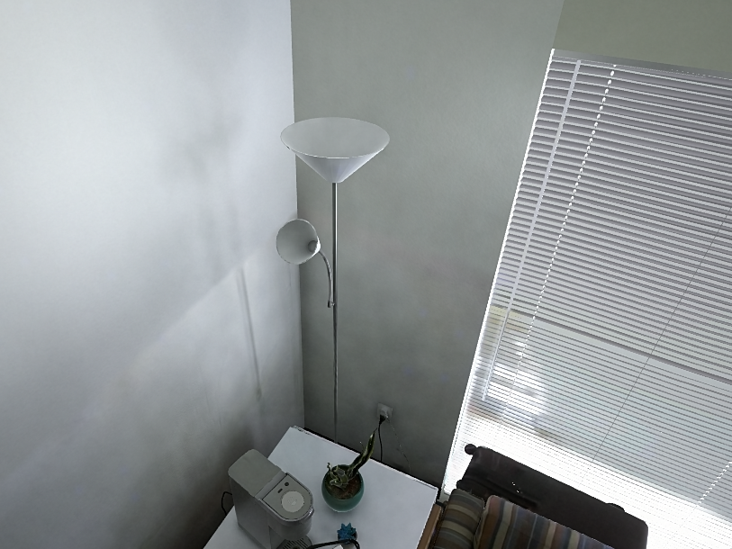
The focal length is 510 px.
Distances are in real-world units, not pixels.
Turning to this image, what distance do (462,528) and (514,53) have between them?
1487 millimetres

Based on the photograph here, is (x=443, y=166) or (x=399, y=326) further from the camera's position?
(x=399, y=326)

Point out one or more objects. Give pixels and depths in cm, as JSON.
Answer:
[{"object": "floor lamp", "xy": [333, 145], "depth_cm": 140.2}, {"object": "green plant", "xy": [349, 489], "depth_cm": 168.6}, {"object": "grey coffee maker", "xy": [257, 479], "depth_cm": 147.8}]

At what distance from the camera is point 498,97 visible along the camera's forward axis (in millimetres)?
1391

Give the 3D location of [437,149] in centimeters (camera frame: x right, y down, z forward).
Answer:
(21.5, -37.7, 154.6)

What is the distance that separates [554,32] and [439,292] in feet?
2.918

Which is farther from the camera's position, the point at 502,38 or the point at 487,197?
the point at 487,197

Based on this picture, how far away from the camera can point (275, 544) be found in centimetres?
156.3

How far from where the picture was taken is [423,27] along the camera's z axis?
137.6 cm

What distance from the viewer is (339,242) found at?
1904 mm

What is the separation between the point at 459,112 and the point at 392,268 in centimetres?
62.1

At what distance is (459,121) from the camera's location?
147.0 centimetres

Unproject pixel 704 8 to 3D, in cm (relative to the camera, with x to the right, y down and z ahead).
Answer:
(73.0, -57.4, 111.4)

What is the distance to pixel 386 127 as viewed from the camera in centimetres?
157.7

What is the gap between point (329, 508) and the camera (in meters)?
1.724

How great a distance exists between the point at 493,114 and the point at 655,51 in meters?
0.396

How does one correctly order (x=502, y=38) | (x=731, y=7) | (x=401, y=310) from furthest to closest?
(x=401, y=310) > (x=502, y=38) > (x=731, y=7)

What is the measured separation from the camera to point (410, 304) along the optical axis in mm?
1917
